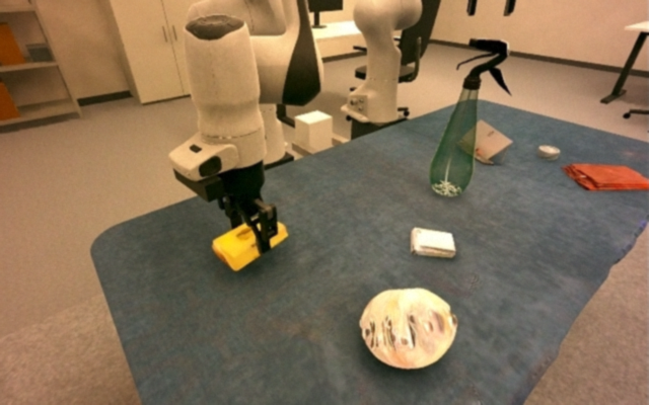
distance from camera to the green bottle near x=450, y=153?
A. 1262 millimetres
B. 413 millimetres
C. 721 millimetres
C. 721 millimetres
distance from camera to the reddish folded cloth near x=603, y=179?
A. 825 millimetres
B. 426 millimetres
A. 825 millimetres
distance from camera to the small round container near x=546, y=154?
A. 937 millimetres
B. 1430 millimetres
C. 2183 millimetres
A. 937 millimetres
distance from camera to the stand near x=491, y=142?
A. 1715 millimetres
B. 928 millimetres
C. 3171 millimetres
B. 928 millimetres
